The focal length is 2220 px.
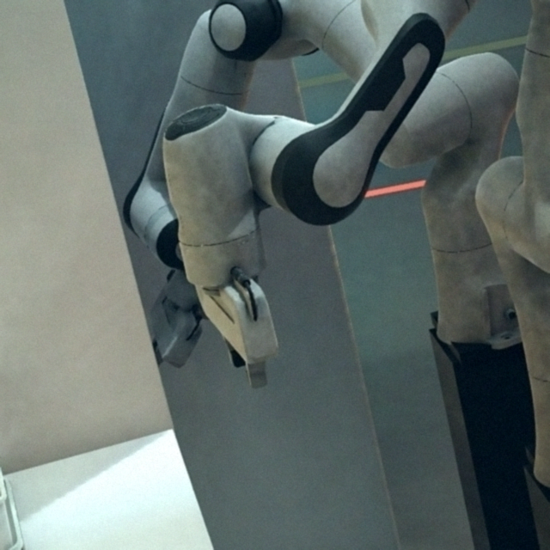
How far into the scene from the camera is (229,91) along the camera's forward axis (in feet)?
10.874

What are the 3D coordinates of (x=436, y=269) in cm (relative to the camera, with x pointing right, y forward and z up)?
(23.0, 316.2, 0.8)

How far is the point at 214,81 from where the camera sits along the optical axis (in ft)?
10.836

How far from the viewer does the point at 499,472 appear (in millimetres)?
3211

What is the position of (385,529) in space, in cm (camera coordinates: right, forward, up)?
(21.0, 421.4, -48.4)

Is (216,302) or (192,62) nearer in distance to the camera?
(216,302)

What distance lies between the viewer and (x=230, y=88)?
3.312 meters

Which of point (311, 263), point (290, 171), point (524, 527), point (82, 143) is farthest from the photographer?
point (311, 263)

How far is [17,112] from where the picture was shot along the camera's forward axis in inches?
115.27

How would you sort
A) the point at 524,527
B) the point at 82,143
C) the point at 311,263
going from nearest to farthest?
1. the point at 82,143
2. the point at 524,527
3. the point at 311,263

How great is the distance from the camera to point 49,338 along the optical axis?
3038 mm

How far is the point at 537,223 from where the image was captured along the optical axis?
2.533m

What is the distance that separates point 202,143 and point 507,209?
1.520 ft

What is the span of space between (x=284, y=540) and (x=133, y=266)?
626mm

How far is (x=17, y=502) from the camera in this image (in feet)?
9.848

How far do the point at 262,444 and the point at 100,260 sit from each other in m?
1.167

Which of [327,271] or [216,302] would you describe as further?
[327,271]

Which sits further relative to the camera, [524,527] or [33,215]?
[524,527]

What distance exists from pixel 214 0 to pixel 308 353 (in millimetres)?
684

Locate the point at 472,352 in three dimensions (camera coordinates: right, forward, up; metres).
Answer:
(0.278, 3.125, -0.109)

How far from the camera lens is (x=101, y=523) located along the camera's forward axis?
2.887 m

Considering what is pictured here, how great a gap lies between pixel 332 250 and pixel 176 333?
0.633 meters

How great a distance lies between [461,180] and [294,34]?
1.092ft
